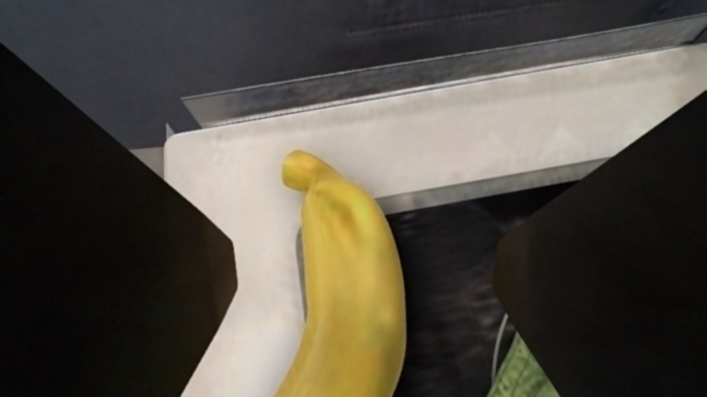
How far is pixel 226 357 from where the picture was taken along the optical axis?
5.11 inches

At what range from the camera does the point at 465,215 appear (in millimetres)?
144

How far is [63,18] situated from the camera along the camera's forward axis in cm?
23.3

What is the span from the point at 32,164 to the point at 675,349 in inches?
2.47

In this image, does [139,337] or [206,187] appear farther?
[206,187]

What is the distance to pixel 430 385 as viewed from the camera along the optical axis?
122mm

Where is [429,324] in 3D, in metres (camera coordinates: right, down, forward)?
(0.024, 0.040, 0.129)

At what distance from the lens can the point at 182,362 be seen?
0.205ft

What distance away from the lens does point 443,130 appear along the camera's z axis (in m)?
0.16

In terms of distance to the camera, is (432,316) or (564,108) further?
(564,108)

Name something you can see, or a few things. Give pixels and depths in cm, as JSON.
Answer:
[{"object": "yellow banana", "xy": [358, 256], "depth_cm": 10.9}]

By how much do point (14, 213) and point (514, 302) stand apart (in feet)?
0.25

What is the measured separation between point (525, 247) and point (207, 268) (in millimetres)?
56

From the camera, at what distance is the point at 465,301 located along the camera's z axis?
13.2 cm

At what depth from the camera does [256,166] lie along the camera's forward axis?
0.16 m

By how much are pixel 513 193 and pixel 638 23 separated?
0.29m

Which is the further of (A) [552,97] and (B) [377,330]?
(A) [552,97]

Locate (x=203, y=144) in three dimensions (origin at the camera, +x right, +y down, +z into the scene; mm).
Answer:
(-59, -21, 161)
